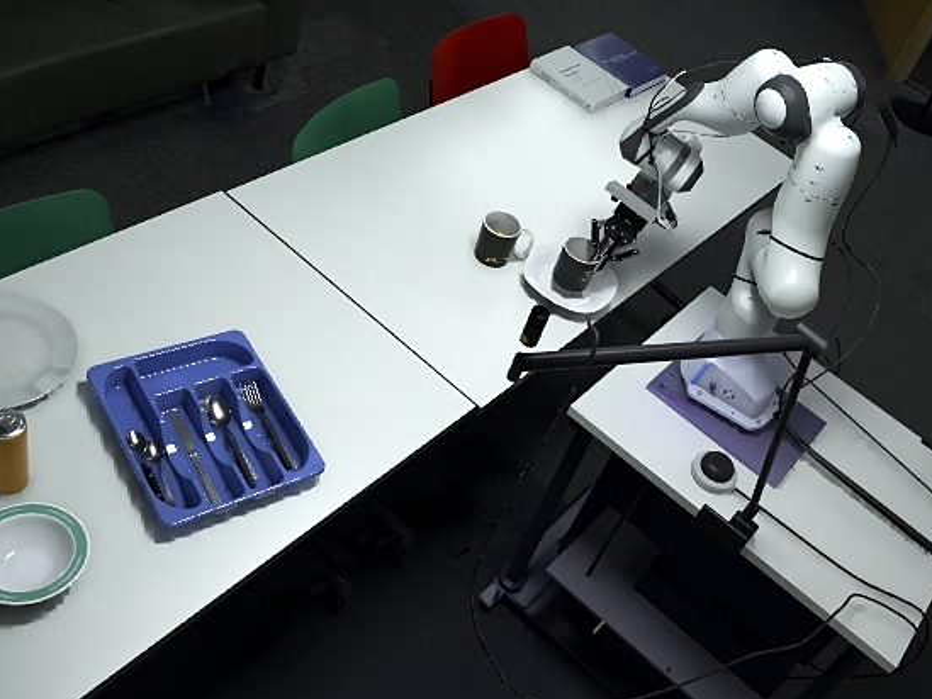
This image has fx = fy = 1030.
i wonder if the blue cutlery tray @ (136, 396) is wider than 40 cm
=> No
